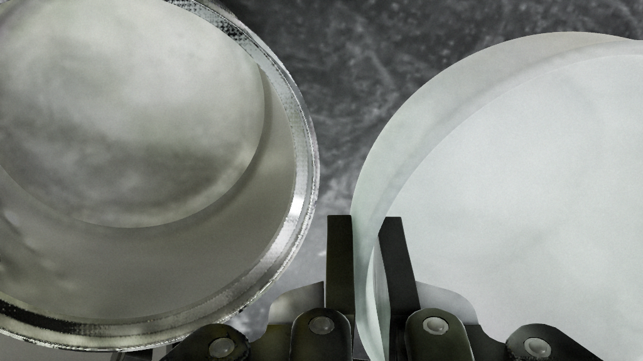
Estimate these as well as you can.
Query: What is the distance between the camera and the point at (39, 116)?
Result: 13.0 inches
Query: the camera and the point at (419, 277) more than 20 inches apart? (yes/no)
Result: No
Query: Which is the more distant of the point at (124, 262) and the point at (545, 348)?
Result: The point at (124, 262)
Query: Ranking the point at (106, 106) and the point at (637, 84) by distance from the camera, which comes out farther?
Result: The point at (106, 106)
Query: Depth of the point at (219, 59) from the viewer?
Result: 13.2 inches
Query: How distant is the point at (39, 116) from the point at (219, 59)?
Result: 4.0 inches
